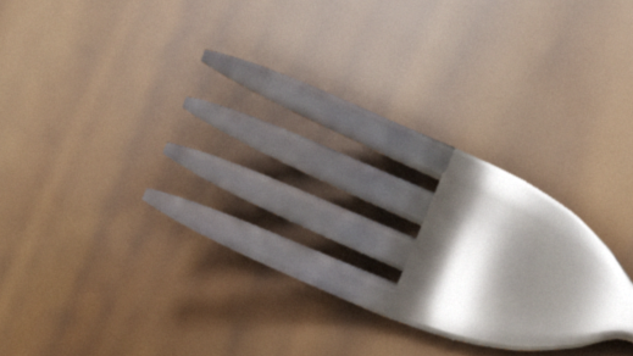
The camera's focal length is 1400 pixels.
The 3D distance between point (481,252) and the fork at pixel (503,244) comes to 0.3 cm.
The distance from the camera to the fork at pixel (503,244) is 18.9 cm.
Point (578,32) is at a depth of 19.3 cm.
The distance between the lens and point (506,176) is 19.0 cm.
